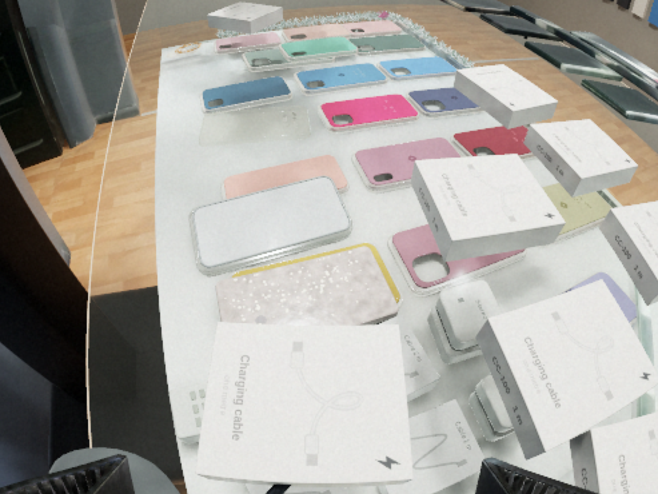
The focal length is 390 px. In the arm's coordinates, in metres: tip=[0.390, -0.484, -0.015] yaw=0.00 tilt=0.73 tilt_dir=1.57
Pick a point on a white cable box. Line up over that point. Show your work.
White cable box: pixel (288, 377)
Where the gripper would land: (306, 478)
Error right in the image ≈ -0.008 m
Error up in the image ≈ 0.042 m
Image right, in the arm's axes = (cos(yaw), sin(yaw)) = (cos(0.00), sin(0.00)) = (1.000, 0.000)
Image up, in the arm's axes = (-sin(yaw), cos(yaw)) = (0.000, 1.000)
Move = error right * image right + error up * image up = -0.008 * (1.000, 0.000) + 0.042 * (0.000, 1.000) = (-0.008, 0.042) m
Goal = tip + move = (0.390, -0.484) + (-0.008, 0.042) = (0.382, -0.442) m
Length of the move = sqrt((-0.008)^2 + 0.042^2) = 0.043 m
Lined up already (within 0.02 m)? 0.043 >= 0.02, so no
